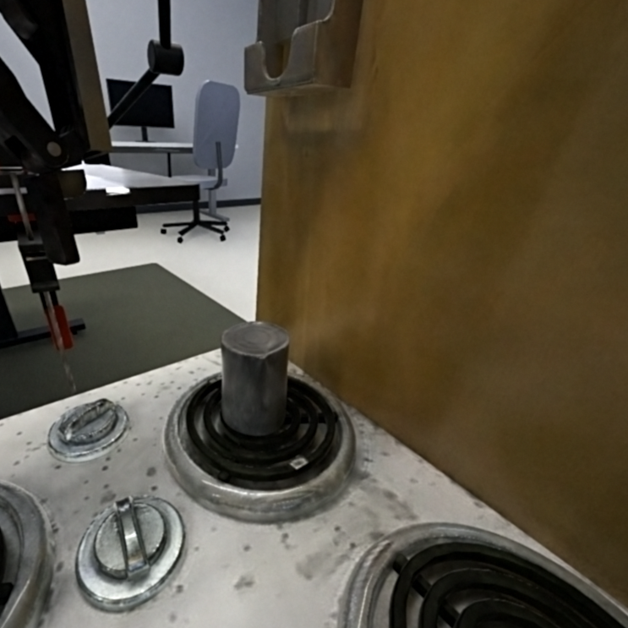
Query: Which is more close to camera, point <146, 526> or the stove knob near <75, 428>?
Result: Point <146, 526>
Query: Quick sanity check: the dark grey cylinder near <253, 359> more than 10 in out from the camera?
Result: No
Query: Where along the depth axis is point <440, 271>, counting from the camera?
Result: ~8 in
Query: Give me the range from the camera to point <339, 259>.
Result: ~10 in
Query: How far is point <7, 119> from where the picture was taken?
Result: ~4 in
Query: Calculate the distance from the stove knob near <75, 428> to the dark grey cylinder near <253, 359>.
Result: ~5 in
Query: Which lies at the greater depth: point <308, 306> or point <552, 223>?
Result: Point <308, 306>
